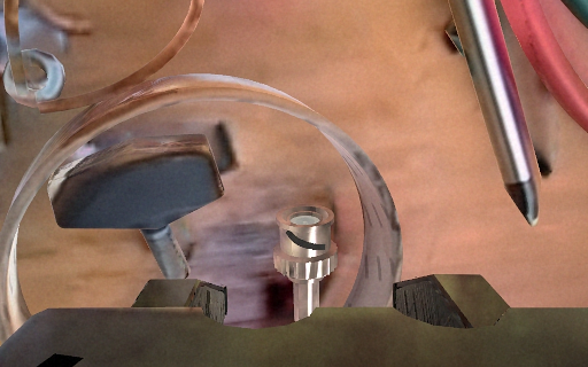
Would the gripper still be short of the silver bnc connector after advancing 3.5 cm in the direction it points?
No.
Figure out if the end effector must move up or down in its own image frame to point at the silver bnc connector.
Up.
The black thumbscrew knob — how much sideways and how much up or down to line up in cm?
3.1 cm left; 2.4 cm up.
